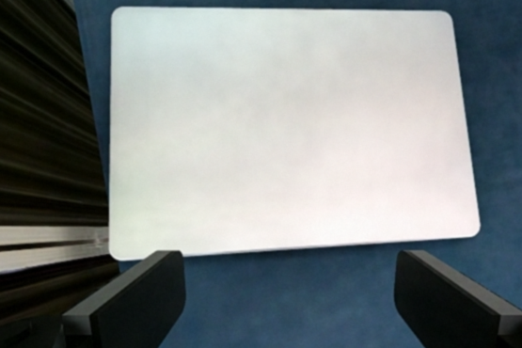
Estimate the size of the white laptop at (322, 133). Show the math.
Actual size ≈ 29.2 cm
Endpoints: (110, 133), (467, 133)
Apparent size = 467 - 110 = 357 px
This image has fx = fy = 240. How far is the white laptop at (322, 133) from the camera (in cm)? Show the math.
Depth = focal length × actual size / apparent size = 240 × 29.2 / 357 = 19.6 cm
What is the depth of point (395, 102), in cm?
20.7
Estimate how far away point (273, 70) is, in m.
0.201
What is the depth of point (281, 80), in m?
0.201
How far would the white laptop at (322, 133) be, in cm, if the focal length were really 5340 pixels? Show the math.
Depth = focal length × actual size / apparent size = 5340 × 29.2 / 357 = 436.8 cm
